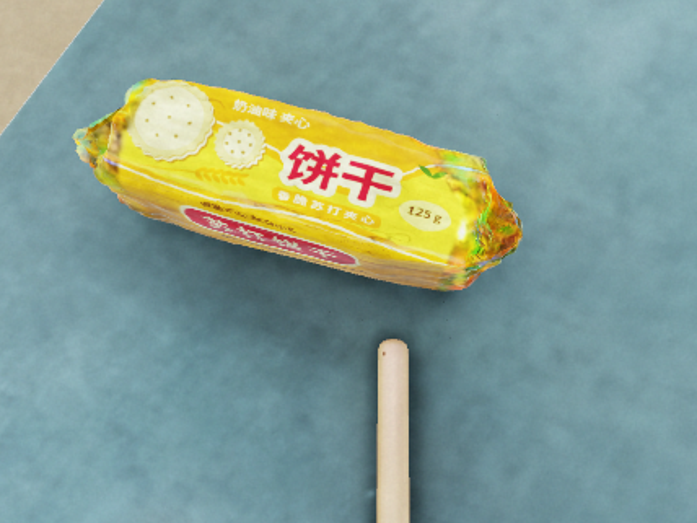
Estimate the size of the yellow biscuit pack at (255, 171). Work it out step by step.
Physical size ≈ 20.4 cm
Edges: (80, 128), (521, 237)
Size in pixels = √((521 − 80)² + (237 − 128)²) = 454 px
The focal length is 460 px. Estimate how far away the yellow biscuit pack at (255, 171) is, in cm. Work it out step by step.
Distance = focal length × physical size ÷ size in pixels = 460 × 20.4 ÷ 454 = 20.7 cm
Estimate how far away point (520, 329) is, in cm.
24.1
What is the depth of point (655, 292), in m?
0.24
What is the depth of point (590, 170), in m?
0.25
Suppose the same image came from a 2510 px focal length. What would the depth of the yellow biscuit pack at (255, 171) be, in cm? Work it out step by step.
Distance = focal length × physical size ÷ size in pixels = 2510 × 20.4 ÷ 454 = 112.8 cm
